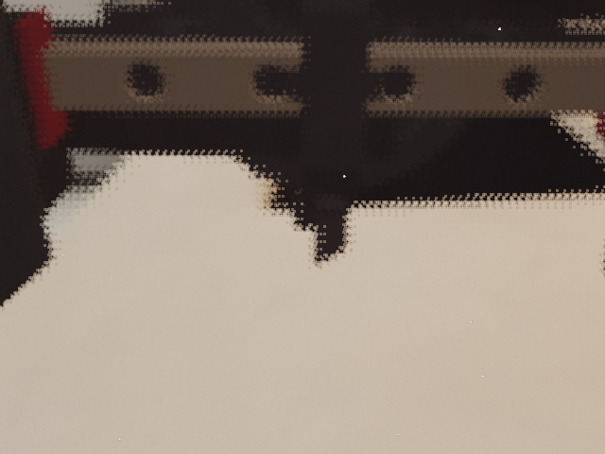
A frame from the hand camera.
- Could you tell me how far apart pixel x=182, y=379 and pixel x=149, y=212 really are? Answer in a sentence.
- A straight line from pixel x=182, y=379 to pixel x=149, y=212 would be 16 mm long.
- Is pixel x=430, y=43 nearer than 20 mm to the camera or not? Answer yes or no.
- no
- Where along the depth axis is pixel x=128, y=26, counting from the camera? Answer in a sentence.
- Pixel x=128, y=26 sits 47 mm from the camera.
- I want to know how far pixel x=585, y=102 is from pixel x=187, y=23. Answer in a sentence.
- The distance from pixel x=585, y=102 to pixel x=187, y=23 is 27 mm.
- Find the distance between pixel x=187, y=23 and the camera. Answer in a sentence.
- Pixel x=187, y=23 is at a depth of 47 mm.
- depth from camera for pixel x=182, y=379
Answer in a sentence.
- Along the camera's viewing axis, pixel x=182, y=379 is 62 mm out.
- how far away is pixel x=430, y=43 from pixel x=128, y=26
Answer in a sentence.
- Measured point to point, pixel x=128, y=26 and pixel x=430, y=43 are 20 mm apart.
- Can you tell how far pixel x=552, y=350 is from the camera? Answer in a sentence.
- The distance between the lens and pixel x=552, y=350 is 59 mm.
